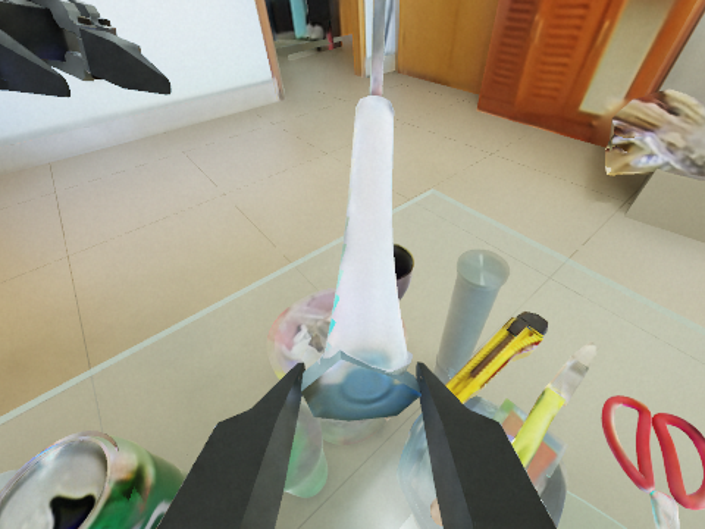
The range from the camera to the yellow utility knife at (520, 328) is 30.6 centimetres.
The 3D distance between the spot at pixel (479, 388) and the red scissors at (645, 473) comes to 12.8 centimetres.
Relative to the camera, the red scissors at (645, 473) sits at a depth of 22.0 centimetres.
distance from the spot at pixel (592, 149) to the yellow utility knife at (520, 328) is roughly 170.5 centimetres
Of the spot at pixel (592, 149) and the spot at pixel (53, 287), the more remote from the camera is the spot at pixel (592, 149).
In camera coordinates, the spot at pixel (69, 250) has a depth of 119.6 centimetres.
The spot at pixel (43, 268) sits 113.4 centimetres from the camera.
